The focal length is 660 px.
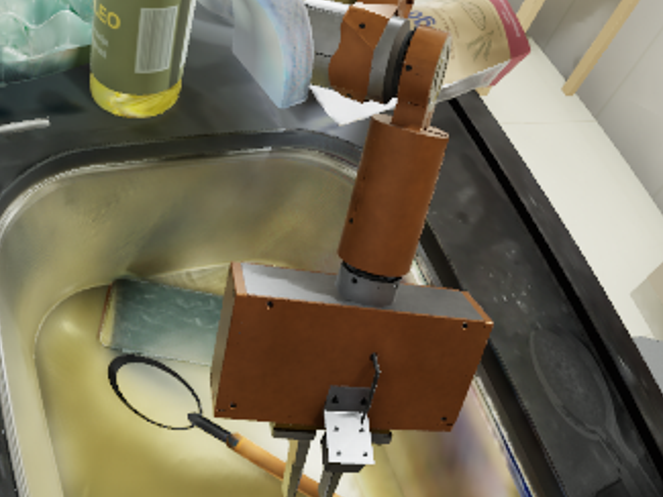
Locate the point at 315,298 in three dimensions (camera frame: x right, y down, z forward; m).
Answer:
(-0.009, 0.027, 0.359)

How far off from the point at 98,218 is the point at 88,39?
14.7cm

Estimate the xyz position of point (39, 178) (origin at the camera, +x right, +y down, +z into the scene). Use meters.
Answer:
(-0.207, -0.051, 0.434)

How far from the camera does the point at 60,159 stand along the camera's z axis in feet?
1.436

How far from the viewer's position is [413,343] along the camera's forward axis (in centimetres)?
37.8

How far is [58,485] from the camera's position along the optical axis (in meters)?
0.438

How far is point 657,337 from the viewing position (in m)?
1.750

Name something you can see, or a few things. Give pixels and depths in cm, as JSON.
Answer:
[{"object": "green scouring sponge", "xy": [184, 312], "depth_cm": 56.1}]

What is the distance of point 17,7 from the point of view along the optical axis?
48.3cm

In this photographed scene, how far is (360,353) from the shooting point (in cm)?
37.3

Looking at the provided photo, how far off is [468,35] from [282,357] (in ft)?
1.114

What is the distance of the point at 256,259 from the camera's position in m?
0.621

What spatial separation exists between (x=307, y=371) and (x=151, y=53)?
236 mm

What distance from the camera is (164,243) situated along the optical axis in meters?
0.554
